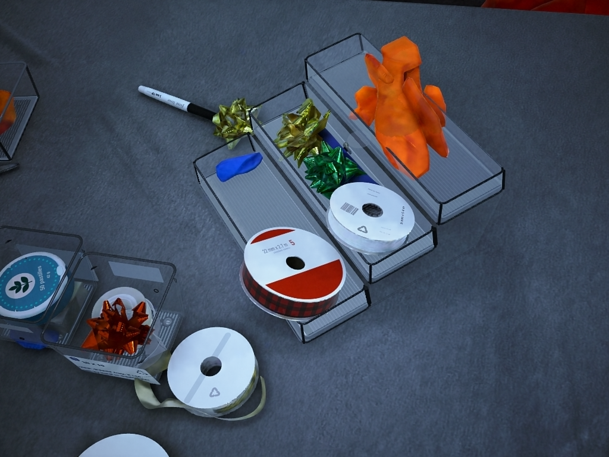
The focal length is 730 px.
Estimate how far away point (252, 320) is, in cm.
71.9
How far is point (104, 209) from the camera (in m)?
0.841
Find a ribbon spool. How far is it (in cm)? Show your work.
Position in the image: (296, 284)
Opposite edges: (243, 258), (340, 290)
Size in the image = sqrt((340 - 243)^2 + (290 - 258)^2) = 102 px
Physical size ≈ 9.4 cm
Distance = focal length * physical size / size in the image = 730 * 9.4 / 102 = 67.3 cm
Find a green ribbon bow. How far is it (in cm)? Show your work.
Position in the image: (320, 175)
Opposite edges: (313, 188), (344, 157)
Size in the image = sqrt((344 - 313)^2 + (188 - 157)^2) = 44 px
Physical size ≈ 4.4 cm
Distance = focal length * physical size / size in the image = 730 * 4.4 / 44 = 73.0 cm
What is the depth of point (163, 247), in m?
0.792
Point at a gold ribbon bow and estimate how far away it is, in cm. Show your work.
Position in the image: (305, 131)
Opposite edges: (293, 156), (312, 100)
Size in the image = sqrt((312 - 293)^2 + (156 - 100)^2) = 59 px
Physical size ≈ 6.6 cm
Distance = focal length * physical size / size in the image = 730 * 6.6 / 59 = 81.7 cm
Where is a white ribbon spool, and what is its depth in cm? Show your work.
Position in the image: (363, 218)
Opposite edges: (330, 205), (409, 232)
Size in the image = sqrt((409 - 330)^2 + (232 - 205)^2) = 83 px
Physical size ≈ 7.7 cm
Distance = focal length * physical size / size in the image = 730 * 7.7 / 83 = 67.7 cm
